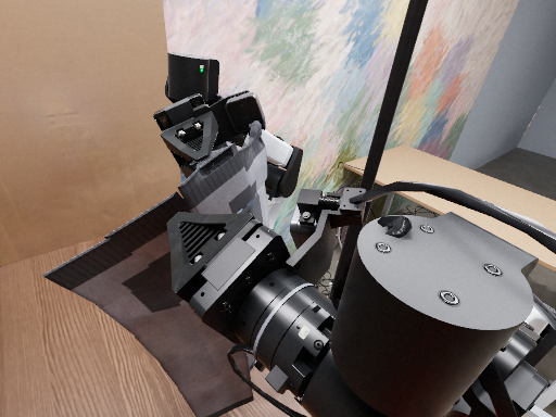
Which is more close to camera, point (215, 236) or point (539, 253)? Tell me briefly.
Checking point (215, 236) against point (539, 253), the one with less depth is point (215, 236).
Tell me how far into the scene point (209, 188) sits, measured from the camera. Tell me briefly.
Looking through the camera, point (209, 188) is about 31.6 cm away.
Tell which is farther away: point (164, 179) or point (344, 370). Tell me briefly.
Of point (164, 179) and point (344, 370), the one farther from the camera is point (164, 179).
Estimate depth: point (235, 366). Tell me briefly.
From where the picture was taken, point (235, 366) is about 18.6 cm away.
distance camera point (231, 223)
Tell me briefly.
The camera sees point (231, 223) at a depth of 19.8 cm.
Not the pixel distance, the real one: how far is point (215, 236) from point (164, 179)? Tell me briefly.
Point (215, 236) and point (164, 179) are 100.7 cm apart.
